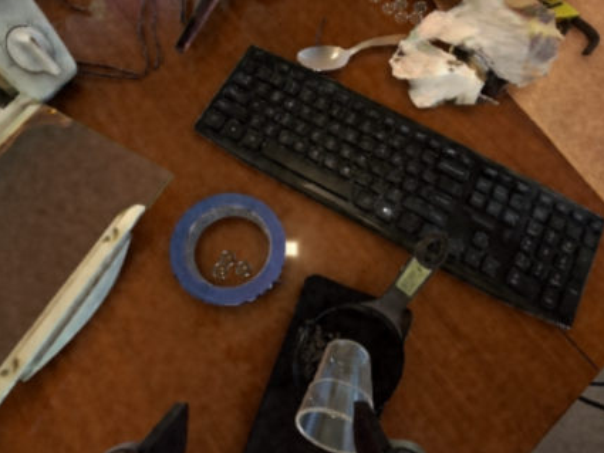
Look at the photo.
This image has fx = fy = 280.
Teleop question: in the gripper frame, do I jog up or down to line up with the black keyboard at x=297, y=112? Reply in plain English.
You'd move up.
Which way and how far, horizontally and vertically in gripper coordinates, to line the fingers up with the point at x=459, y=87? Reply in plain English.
The alignment correction needed for the point at x=459, y=87 in the gripper's frame is 21 centimeters to the right and 28 centimeters up.
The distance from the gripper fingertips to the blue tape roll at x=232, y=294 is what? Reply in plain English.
12 centimeters from the fingertips.
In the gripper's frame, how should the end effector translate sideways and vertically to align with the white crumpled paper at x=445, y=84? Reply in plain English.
Shift 19 centimeters to the right and 29 centimeters up.
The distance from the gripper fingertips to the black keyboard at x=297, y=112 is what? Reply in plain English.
29 centimeters from the fingertips.
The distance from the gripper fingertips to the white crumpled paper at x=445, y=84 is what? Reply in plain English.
38 centimeters from the fingertips.
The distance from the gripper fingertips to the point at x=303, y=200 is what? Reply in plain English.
21 centimeters from the fingertips.
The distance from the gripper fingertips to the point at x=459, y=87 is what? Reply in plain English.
38 centimeters from the fingertips.
